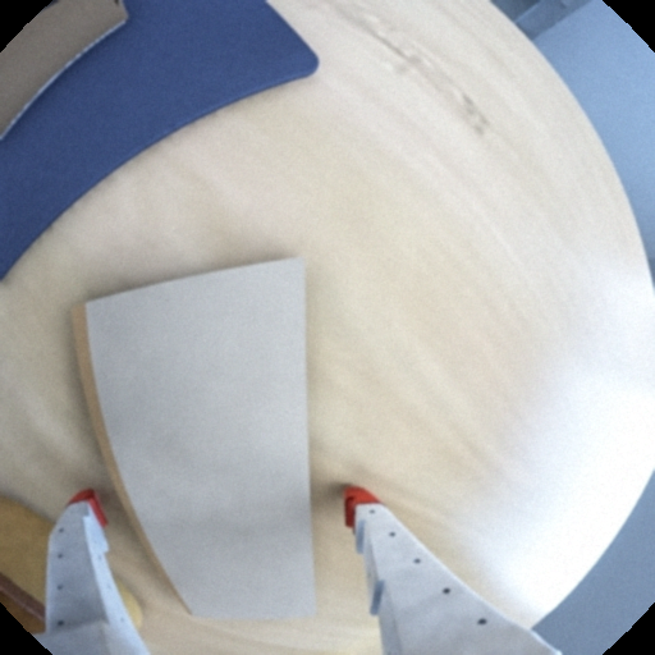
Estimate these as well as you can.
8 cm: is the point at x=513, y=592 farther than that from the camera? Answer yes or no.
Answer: Yes
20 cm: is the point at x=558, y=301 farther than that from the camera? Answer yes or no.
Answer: No
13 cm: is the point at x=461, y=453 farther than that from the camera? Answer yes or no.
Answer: No
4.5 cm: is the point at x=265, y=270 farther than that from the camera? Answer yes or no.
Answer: Yes
